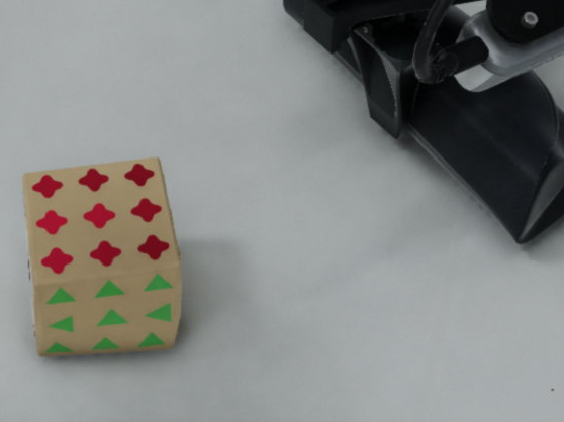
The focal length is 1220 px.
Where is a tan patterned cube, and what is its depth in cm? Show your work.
Location: (93, 260)
Endpoints: (96, 164), (111, 352)
Size in the image = √((111 - 96)² + (352 - 164)²) = 189 px
Real size ≈ 7.6 cm
Depth = focal length · real size / size in the image = 1220 · 7.6 / 189 = 49.1 cm
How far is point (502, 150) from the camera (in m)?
0.525
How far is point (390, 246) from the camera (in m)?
0.546
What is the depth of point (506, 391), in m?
0.499
